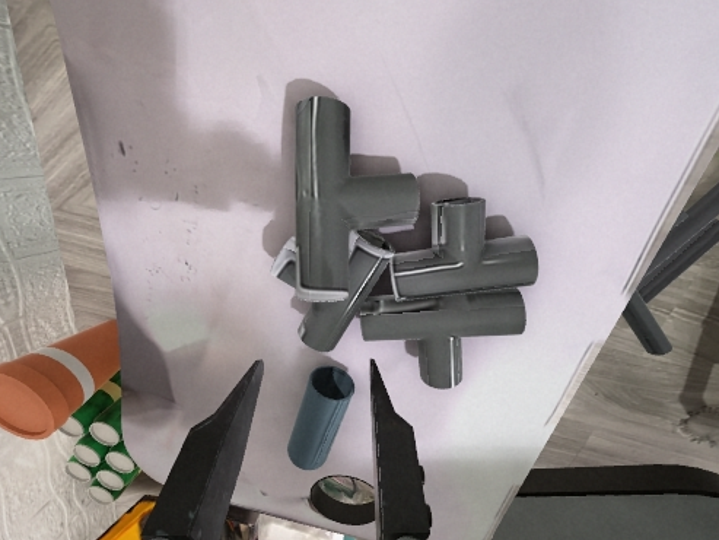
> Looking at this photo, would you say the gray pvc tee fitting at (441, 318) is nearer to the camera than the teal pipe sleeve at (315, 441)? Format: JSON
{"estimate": true}
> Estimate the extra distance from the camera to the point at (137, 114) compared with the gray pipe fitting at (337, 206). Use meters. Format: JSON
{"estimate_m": 0.037}
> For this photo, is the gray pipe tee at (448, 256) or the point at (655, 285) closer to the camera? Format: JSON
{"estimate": "gray pipe tee at (448, 256)"}
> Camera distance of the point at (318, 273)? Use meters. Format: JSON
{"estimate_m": 0.158}
